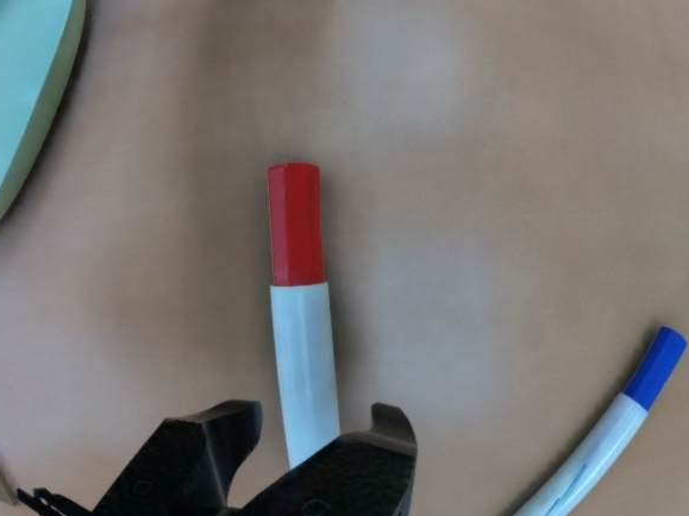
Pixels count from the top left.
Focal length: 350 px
**What's the straight distance from the red capped pen seen at [301, 307] over to the surface at [503, 51] (cm)?**
around 11.4 cm

**What's the straight distance from the surface at [652, 335] over to the surface at [213, 0] (cm)?**
around 23.0 cm

**What's the straight distance from the surface at [25, 106] over to the surface at [589, 469] (cm)?**
around 29.6 cm

**What's the straight distance from the surface at [314, 35] over to the surface at [513, 394] (cm)?**
around 14.7 cm

**How far off is the red capped pen seen at [301, 307] from whoever took this picture (cm)?**
around 9.4 cm

**Where along the depth axis is the surface at [503, 51], counting from the camera (cm)?**
around 10.4 cm

**Distance of the surface at [314, 35] from the lens (cm)?**
around 10.6 cm

